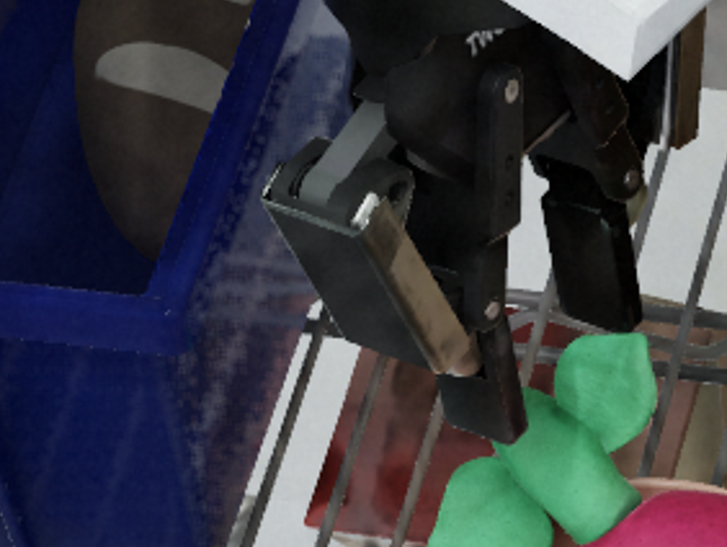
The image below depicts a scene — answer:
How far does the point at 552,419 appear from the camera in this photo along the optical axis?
1.387 m

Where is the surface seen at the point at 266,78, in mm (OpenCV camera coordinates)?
(-24, -49, 1396)

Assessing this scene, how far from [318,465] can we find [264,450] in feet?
0.089

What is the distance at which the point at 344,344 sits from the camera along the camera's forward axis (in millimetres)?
2507

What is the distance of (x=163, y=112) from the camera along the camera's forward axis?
1503mm

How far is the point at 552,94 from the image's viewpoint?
1.309 meters

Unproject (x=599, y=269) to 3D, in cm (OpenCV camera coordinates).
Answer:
(5.8, -0.1, 135.7)

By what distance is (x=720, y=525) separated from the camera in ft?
4.506

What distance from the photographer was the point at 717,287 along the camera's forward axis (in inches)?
98.53

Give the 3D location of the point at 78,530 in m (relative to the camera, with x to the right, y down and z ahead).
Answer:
(-0.075, 0.067, 1.448)

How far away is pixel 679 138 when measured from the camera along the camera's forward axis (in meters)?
1.345

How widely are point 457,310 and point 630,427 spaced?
85 millimetres

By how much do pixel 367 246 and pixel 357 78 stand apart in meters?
0.042

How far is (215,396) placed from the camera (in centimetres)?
143.0

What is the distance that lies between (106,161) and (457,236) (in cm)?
22.8

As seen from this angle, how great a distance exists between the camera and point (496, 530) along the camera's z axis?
4.566ft

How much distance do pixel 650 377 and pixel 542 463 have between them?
42 millimetres
